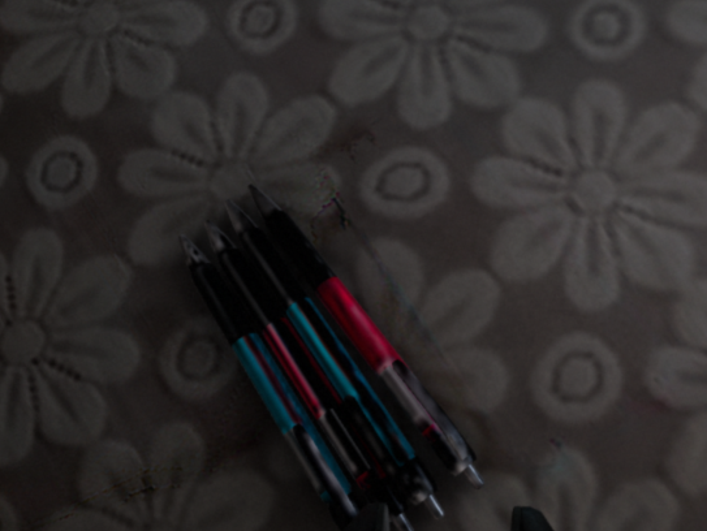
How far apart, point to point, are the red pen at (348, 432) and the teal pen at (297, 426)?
Approximately 1.7 cm.

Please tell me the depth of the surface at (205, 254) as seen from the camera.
Approximately 26.4 cm.

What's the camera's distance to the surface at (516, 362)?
Approximately 22.3 cm.

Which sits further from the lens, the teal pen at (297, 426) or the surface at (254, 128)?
The surface at (254, 128).

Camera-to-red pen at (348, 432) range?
Approximately 22.2 cm.

